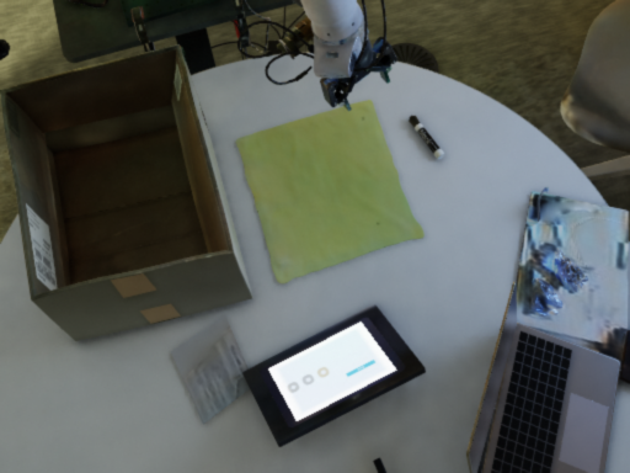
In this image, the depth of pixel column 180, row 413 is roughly 1.42 m.
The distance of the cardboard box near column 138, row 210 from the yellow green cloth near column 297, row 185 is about 0.34 m.
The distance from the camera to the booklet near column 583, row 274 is 1.50 m.
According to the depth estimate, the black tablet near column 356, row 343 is 1.42 m from the camera.
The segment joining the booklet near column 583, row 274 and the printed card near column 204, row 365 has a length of 0.78 m.
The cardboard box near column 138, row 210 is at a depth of 1.60 m.
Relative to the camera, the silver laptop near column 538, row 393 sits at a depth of 1.40 m.
